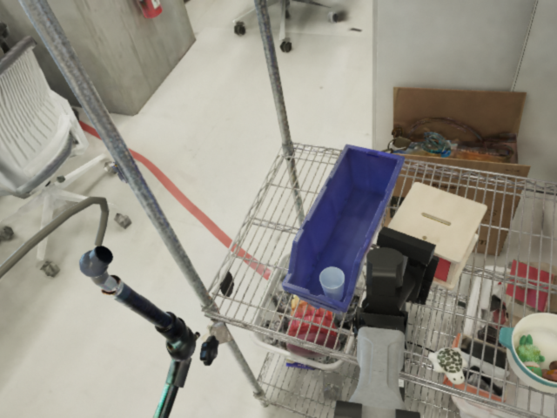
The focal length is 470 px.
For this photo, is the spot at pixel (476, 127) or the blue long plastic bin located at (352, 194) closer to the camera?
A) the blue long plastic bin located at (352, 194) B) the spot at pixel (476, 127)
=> A
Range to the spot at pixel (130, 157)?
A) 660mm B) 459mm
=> A
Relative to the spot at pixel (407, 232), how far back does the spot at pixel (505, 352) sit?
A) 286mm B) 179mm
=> A
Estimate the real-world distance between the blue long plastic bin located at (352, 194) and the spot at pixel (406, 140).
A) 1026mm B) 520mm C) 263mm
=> B
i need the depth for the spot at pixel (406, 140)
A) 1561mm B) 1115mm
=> A
